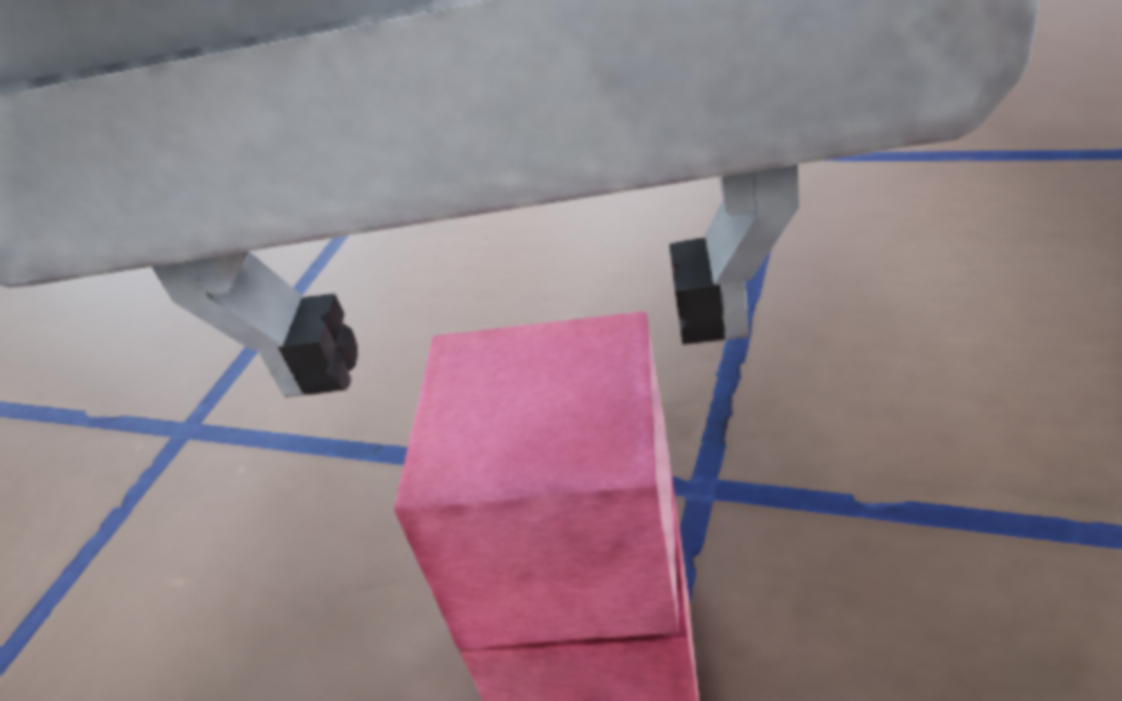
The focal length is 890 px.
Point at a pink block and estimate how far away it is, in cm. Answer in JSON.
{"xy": [560, 442], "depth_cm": 19.9}
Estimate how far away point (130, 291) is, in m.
0.516
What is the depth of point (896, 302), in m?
0.389
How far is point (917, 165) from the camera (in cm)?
46.6
